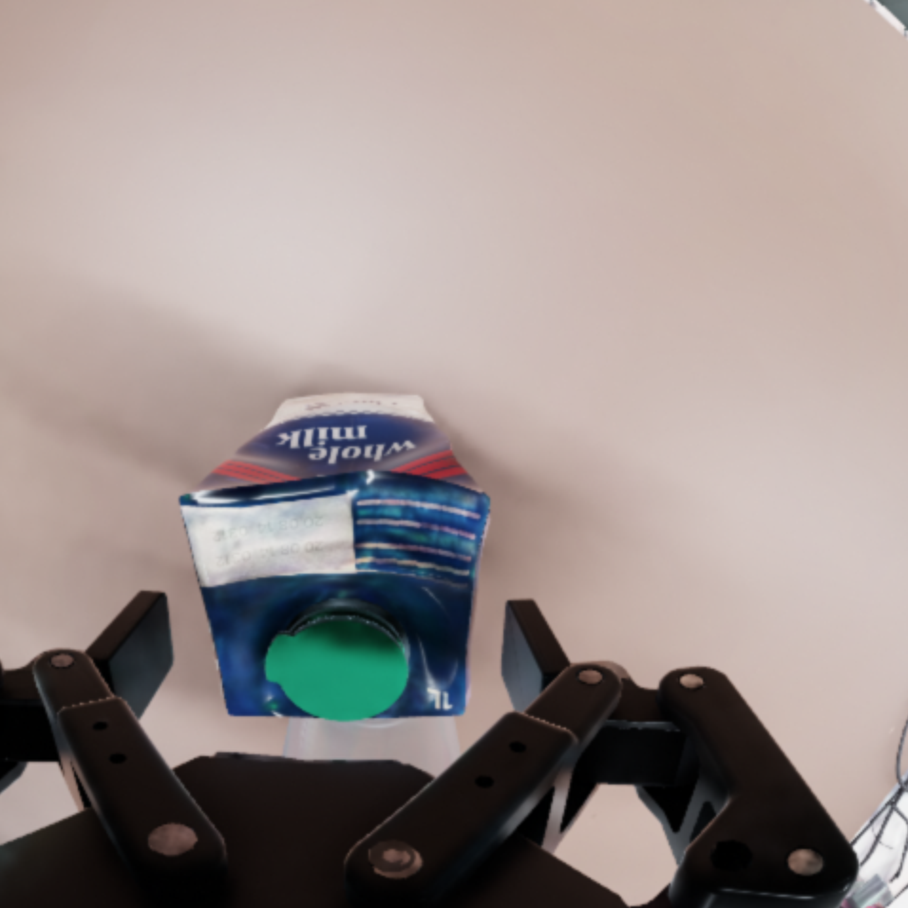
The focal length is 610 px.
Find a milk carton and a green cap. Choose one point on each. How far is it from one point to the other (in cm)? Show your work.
Milk carton: pixel (323, 521), depth ≈ 13.2 cm
Green cap: pixel (327, 669), depth ≈ 13.7 cm
Gap across the image ≈ 4.0 cm
Depth gap = 13.7 - 13.2 = 0.5 cm
Total distance = sqrt(gap across the image^2 + depth gap^2) = sqrt(4.0^2 + 0.5^2) = 4.0 cm
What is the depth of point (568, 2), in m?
0.31
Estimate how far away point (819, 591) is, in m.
0.34
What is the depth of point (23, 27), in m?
0.31
